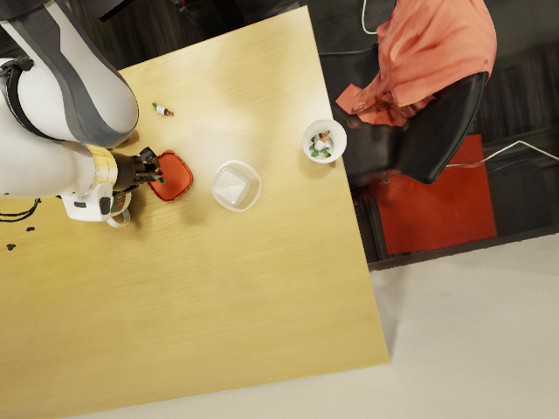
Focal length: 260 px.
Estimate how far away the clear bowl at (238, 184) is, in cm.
64.2
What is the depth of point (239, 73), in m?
0.64
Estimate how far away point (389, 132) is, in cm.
86.4
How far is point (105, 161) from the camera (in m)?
0.42
